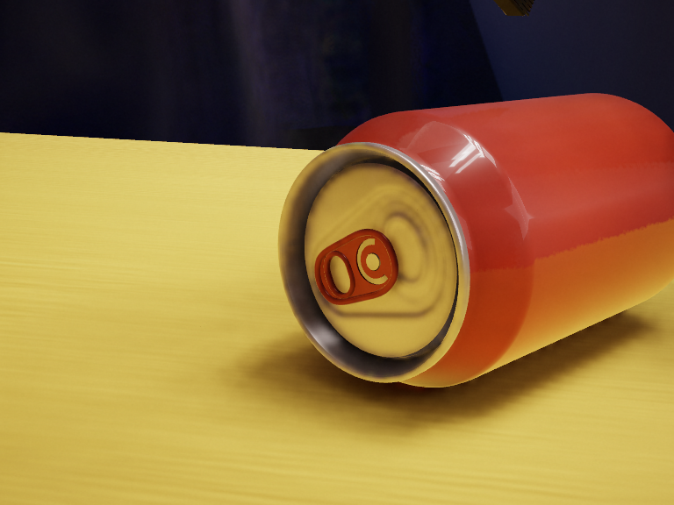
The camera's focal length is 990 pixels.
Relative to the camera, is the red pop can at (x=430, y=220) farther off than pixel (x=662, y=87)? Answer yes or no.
No.
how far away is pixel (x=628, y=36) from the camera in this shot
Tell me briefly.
In this image, the depth of pixel (x=628, y=36) is roughly 903 millimetres.
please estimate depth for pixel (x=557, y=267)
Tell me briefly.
Pixel (x=557, y=267) appears at a camera distance of 219 millimetres.
